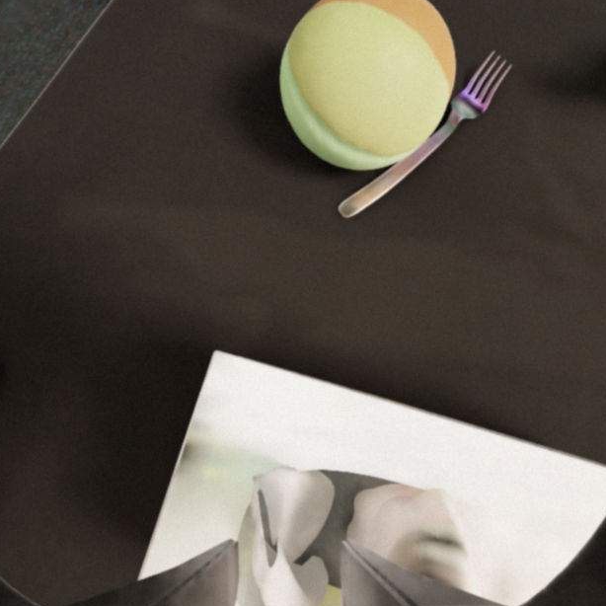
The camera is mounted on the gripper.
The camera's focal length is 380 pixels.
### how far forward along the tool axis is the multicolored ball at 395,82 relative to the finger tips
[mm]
130 mm

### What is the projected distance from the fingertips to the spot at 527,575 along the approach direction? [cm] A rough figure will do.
3 cm

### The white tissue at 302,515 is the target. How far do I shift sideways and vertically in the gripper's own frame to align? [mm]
4 mm to the right; 30 mm down

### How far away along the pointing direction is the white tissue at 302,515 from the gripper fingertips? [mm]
40 mm

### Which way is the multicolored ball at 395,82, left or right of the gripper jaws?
right

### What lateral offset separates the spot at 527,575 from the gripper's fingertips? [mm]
84 mm to the right

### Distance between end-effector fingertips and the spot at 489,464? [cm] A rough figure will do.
9 cm

